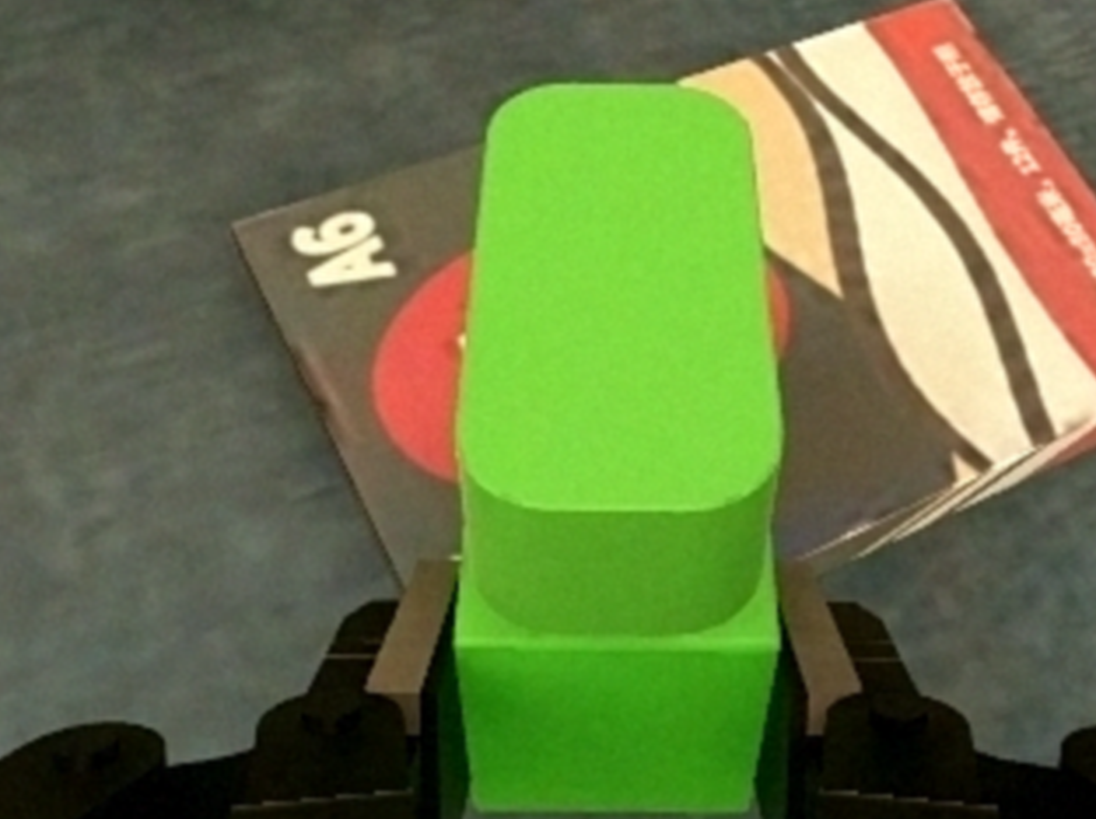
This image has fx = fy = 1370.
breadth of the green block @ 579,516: 28 mm
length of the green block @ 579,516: 80 mm
